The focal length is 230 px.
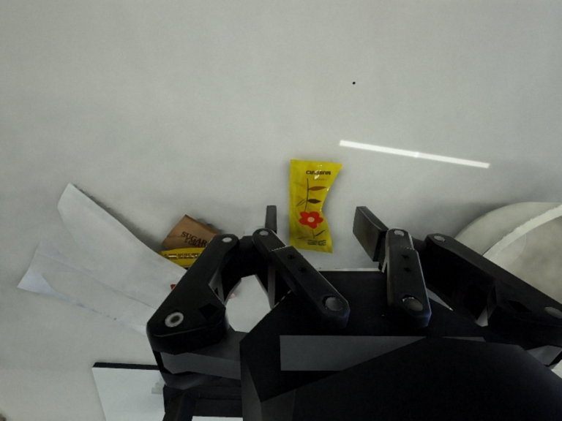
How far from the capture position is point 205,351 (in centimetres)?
7.1

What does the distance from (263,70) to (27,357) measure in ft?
1.224

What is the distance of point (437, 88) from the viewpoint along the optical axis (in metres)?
0.157

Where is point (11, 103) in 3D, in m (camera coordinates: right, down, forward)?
(-0.174, -0.069, 0.149)

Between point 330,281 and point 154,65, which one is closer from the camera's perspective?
point 330,281

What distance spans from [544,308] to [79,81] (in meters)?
0.254

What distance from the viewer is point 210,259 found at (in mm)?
99

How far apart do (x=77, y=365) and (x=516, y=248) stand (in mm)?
466

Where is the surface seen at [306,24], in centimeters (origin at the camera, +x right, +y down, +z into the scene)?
(1.6, -11.2, 13.9)

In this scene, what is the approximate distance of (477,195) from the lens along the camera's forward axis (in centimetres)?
19.1

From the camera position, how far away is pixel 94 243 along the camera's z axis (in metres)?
0.192

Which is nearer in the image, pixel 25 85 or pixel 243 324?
pixel 25 85

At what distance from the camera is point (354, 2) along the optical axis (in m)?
0.136

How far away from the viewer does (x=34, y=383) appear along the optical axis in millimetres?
266

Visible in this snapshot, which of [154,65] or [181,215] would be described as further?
[181,215]

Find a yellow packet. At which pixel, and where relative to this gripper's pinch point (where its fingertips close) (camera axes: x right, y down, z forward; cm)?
[301, 227], offset (-0.8, 1.1, 1.7)

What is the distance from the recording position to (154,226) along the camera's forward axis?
0.190 m

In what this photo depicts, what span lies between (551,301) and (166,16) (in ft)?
0.732

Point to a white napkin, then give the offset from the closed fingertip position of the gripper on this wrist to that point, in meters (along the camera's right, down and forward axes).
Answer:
[136, 273], offset (-0.150, 0.052, 0.029)
